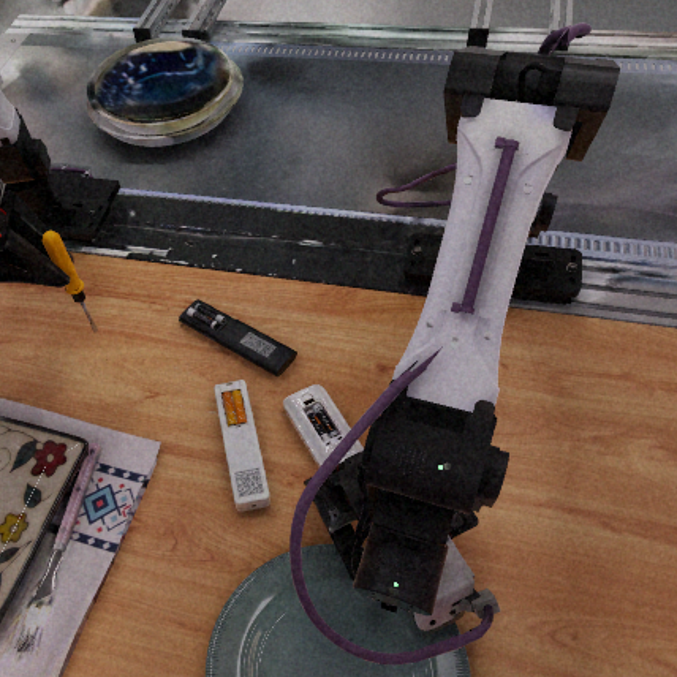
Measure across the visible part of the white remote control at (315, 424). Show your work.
Real span ≈ 4.9 cm
Opposite edges: (299, 434), (338, 410)
Span in the image = √((338 − 299)² + (434 − 410)²) = 46 px
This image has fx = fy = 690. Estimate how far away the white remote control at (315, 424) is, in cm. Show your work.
Distance = focal length × real span ÷ span in the image = 690 × 4.9 ÷ 46 = 73.5 cm
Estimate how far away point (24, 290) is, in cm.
91.5
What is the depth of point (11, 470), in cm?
74.2
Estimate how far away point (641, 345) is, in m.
0.76
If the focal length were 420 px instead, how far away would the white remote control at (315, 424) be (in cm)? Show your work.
Distance = focal length × real span ÷ span in the image = 420 × 4.9 ÷ 46 = 44.7 cm
